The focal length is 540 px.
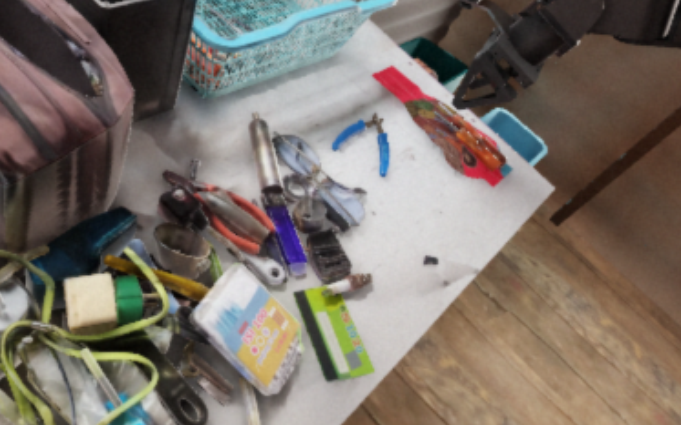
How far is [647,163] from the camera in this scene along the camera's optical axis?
6.985ft

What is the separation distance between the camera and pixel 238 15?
737 millimetres

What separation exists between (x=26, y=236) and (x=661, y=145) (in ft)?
7.305

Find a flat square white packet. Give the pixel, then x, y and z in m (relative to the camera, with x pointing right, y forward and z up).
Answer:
[263, 345], at (-0.063, 0.436, -0.108)

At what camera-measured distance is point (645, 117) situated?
2067 millimetres

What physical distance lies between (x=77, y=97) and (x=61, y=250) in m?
0.114

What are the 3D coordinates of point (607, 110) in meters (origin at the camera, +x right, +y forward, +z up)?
(1.021, 2.135, 0.393)

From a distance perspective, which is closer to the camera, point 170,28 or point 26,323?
point 26,323

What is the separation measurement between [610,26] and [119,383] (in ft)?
1.881

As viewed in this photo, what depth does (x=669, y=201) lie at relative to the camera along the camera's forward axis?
214.0 centimetres

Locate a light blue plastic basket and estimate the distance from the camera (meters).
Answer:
(276, 31), 0.563 meters

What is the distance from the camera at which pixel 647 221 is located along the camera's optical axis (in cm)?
221.9

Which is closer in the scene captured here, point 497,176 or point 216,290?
point 216,290

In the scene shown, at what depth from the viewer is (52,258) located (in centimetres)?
38.5

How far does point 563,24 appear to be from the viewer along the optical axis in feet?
1.922

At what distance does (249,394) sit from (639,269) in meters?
2.307

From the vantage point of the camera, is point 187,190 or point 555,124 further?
point 555,124

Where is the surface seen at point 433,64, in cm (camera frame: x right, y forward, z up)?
(28.4, 168.2, 45.5)

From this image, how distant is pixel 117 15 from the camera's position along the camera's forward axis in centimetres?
43.3
